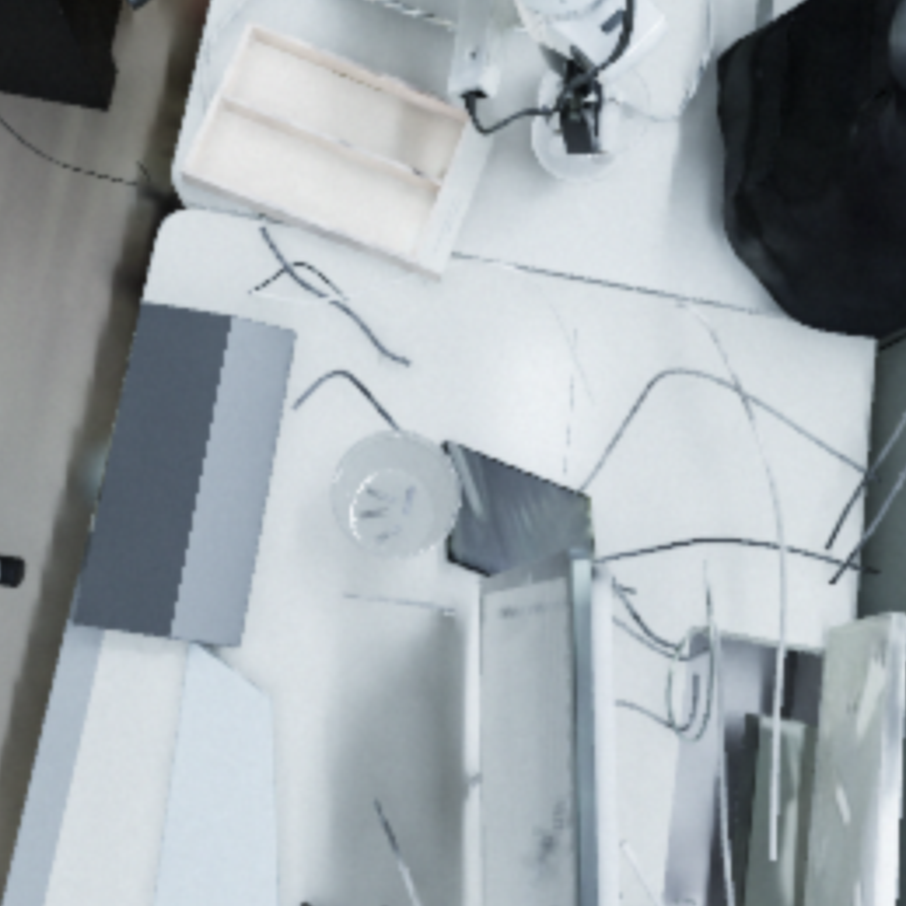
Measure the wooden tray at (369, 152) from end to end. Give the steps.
True size: about 27.9 cm
Endpoints: (213, 99), (468, 201)
Size in pixels = sqrt((468 - 213)^2 + (201 - 99)^2) = 275 px
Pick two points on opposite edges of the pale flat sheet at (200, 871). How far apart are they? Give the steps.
True size: about 10.6 cm
Endpoints: (158, 871), (278, 871)
Size in pixels = 278 - 158 = 120 px
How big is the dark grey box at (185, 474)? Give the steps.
True size: about 30.3 cm
Endpoints: (156, 636), (215, 312)
Size in pixels = sqrt((215 - 156)^2 + (636 - 312)^2) = 329 px
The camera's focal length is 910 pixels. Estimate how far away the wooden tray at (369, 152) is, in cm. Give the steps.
Distance from the camera = focal length * true size / size in pixels = 910 * 27.9 / 275 = 92.3 cm
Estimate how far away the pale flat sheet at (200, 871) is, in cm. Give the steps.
Distance from the camera = focal length * true size / size in pixels = 910 * 10.6 / 120 = 80.4 cm
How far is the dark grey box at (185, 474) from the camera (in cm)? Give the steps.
Distance from the camera = focal length * true size / size in pixels = 910 * 30.3 / 329 = 83.8 cm
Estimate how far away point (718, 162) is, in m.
0.985
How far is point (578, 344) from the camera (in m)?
0.938
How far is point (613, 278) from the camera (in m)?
0.953
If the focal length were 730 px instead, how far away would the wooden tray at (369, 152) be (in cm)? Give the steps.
Distance from the camera = focal length * true size / size in pixels = 730 * 27.9 / 275 = 74.1 cm
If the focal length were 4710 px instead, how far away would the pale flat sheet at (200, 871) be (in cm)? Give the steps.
Distance from the camera = focal length * true size / size in pixels = 4710 * 10.6 / 120 = 416.1 cm
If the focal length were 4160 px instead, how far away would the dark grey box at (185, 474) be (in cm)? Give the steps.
Distance from the camera = focal length * true size / size in pixels = 4160 * 30.3 / 329 = 383.1 cm
